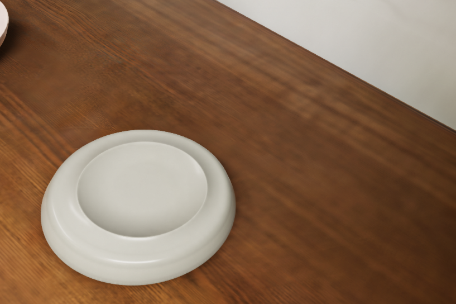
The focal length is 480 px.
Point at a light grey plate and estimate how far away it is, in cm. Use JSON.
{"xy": [148, 190], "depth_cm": 46.0}
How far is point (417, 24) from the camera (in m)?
0.643
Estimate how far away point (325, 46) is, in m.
0.744
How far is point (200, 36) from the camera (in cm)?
73.4
